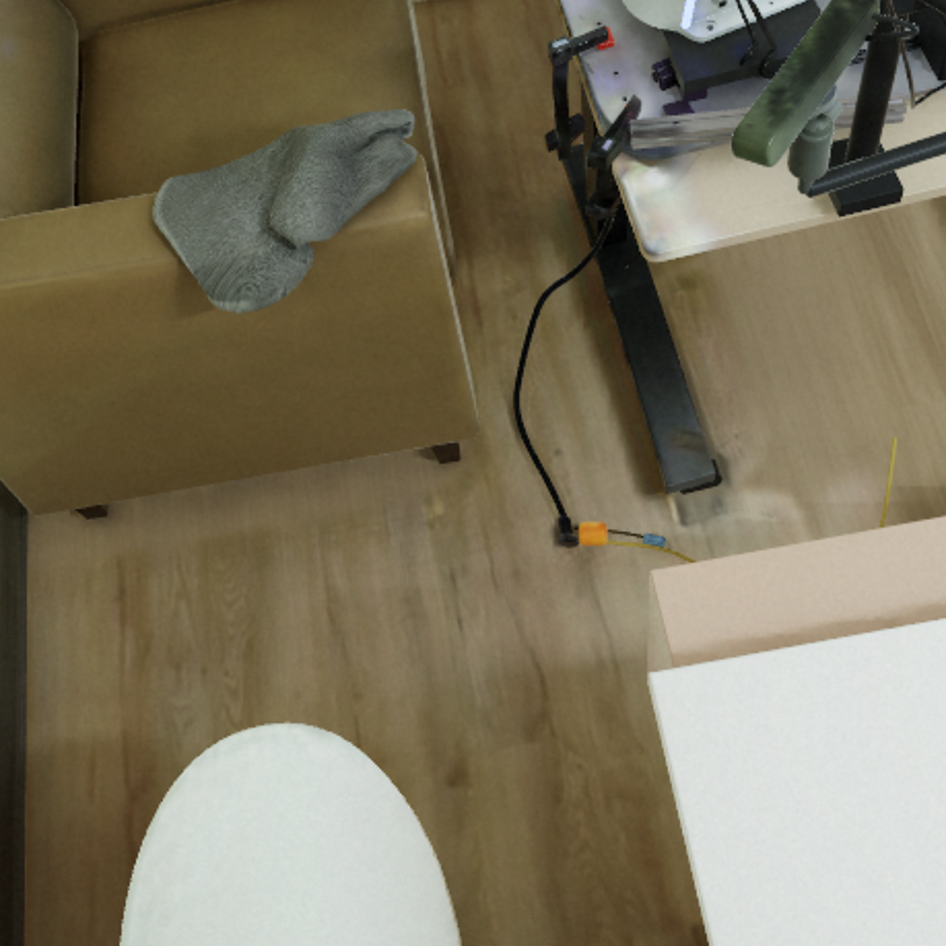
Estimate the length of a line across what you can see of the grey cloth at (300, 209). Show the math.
Actual size ≈ 28.9 cm
Edges: (181, 257), (409, 166)
Size in pixels = √((409 - 181)² + (257 - 166)²) = 245 px
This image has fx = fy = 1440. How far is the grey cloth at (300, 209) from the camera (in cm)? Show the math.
Depth = focal length × actual size / size in pixels = 1440 × 28.9 / 245 = 169.9 cm
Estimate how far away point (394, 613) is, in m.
2.179
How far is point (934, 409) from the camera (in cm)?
226.1
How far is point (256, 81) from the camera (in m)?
2.130
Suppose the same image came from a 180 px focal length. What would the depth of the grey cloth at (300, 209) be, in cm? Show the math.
Depth = focal length × actual size / size in pixels = 180 × 28.9 / 245 = 21.2 cm
